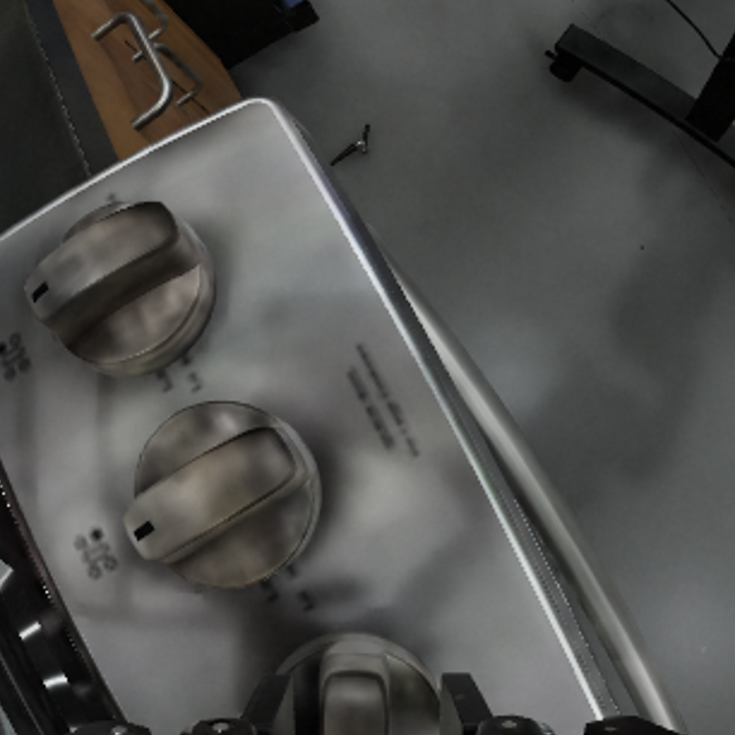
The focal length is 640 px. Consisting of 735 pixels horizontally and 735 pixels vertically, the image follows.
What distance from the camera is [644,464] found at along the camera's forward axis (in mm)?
1004

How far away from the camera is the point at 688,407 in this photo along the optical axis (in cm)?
99.3

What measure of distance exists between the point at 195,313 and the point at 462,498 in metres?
0.091

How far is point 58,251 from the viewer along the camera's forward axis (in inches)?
5.93

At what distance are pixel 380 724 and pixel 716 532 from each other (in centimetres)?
104.8

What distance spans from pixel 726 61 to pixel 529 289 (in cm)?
50.7

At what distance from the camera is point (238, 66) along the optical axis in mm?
1227

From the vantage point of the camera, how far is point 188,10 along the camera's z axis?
3.262 feet

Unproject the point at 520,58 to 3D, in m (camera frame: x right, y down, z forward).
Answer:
(0.283, -0.591, 1.095)

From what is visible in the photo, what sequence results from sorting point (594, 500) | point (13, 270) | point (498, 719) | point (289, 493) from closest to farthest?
point (498, 719) → point (289, 493) → point (13, 270) → point (594, 500)

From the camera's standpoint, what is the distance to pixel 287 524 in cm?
15.7

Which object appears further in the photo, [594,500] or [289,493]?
[594,500]

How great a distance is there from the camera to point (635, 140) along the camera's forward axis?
1039mm

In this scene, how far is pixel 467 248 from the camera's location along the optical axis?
109.7 cm

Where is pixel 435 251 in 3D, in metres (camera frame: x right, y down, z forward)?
(0.119, -0.206, 1.109)

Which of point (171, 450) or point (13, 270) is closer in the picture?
point (171, 450)

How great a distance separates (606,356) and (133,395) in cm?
97.3
